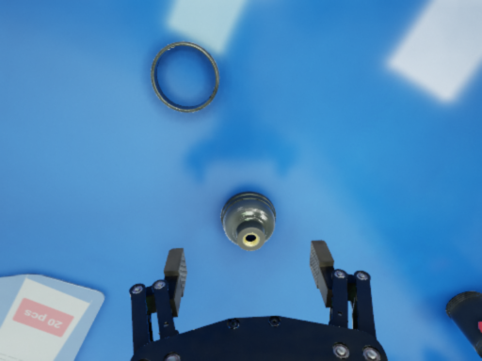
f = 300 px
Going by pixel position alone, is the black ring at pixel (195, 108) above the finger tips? Yes.
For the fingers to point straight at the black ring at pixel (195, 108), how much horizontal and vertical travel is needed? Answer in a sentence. For the TCP to aim directly at the black ring, the required in-plane correction is 1.2 inches left and 2.9 inches up.
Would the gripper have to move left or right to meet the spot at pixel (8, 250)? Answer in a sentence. In the photo, the spot at pixel (8, 250) is found to the left of the gripper.
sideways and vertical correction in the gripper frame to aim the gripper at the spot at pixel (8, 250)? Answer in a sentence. In the end effector's frame, pointing the fingers straight at the spot at pixel (8, 250) calls for a shift of 7.3 inches left and 1.5 inches down.
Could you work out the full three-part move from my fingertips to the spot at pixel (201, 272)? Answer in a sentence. The gripper-frame move from the fingertips to the spot at pixel (201, 272) is 1.4 inches left, 2.6 inches down and 2.5 inches forward.
